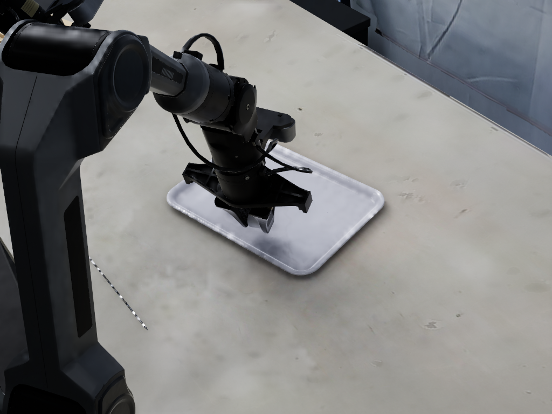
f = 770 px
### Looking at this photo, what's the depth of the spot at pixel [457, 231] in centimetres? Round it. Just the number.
100

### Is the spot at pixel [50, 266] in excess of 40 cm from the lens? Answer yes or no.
Yes.

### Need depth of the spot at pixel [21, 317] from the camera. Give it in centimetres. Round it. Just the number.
192

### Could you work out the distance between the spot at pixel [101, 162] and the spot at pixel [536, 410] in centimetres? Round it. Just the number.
70

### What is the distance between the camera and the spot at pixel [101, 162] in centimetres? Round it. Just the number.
115

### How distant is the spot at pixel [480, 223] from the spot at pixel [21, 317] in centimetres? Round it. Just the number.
131

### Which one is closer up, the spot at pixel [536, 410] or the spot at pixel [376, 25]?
spot at pixel [536, 410]

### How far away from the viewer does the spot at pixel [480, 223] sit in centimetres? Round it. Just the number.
100

